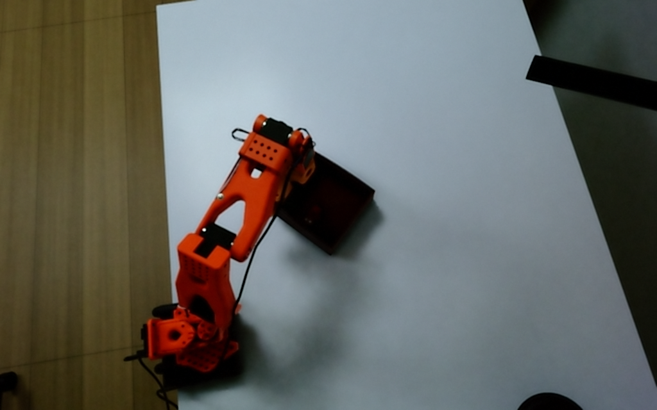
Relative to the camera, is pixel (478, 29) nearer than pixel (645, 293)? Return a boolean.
True
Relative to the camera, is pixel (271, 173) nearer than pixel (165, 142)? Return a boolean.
True
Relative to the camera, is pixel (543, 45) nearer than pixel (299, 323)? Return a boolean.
False
